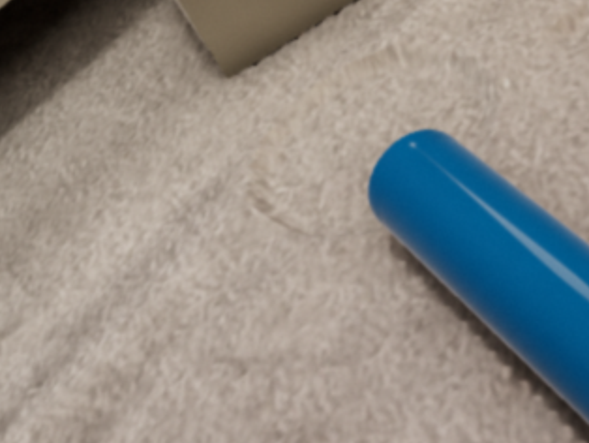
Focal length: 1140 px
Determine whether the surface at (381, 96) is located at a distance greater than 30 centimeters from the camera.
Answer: no
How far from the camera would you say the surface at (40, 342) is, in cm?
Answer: 22.0 centimeters
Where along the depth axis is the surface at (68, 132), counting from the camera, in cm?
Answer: 26.4 centimeters
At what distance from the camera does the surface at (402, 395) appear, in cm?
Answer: 17.3 centimeters
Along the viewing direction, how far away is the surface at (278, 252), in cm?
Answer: 20.5 centimeters
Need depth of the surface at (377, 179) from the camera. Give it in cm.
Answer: 18.2 centimeters
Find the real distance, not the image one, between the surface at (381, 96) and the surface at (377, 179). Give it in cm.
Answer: 4.9 centimeters
